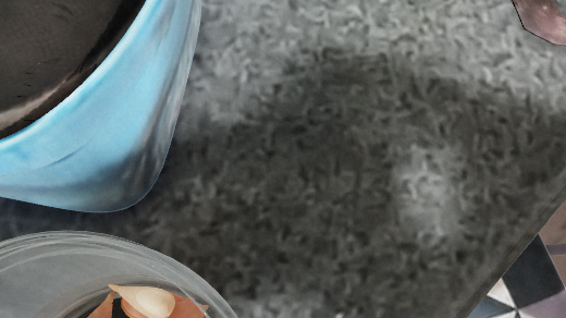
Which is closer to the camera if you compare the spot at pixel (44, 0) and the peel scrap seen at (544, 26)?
The spot at pixel (44, 0) sits closer.

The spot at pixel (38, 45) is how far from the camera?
Roughly 23.8 cm from the viewpoint.

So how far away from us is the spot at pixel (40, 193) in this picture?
23.5 cm or so.

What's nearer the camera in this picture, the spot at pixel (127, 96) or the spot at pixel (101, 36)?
The spot at pixel (127, 96) is the nearer one.

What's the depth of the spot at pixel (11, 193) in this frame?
I'd say 24.2 cm.

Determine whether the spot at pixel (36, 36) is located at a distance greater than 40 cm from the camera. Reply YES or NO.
NO

